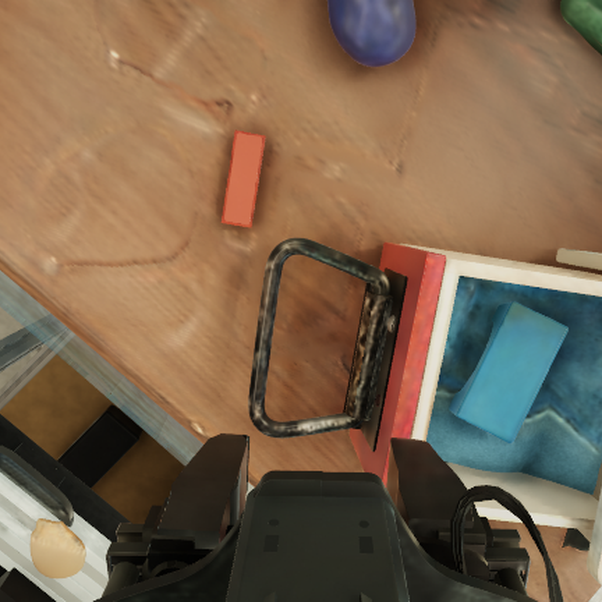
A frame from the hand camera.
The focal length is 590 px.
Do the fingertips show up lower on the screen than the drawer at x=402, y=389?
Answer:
Yes
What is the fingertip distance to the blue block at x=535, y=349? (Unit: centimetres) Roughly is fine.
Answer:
Approx. 13 centimeters
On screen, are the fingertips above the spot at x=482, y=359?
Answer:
No
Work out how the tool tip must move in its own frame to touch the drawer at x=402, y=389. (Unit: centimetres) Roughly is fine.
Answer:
Right by 4 centimeters, down by 1 centimeter, forward by 7 centimeters
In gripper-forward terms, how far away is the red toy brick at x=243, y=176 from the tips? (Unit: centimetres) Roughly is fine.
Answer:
Approx. 15 centimeters
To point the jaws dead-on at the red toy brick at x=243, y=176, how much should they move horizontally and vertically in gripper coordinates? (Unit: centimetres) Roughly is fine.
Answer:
Left by 4 centimeters, up by 7 centimeters
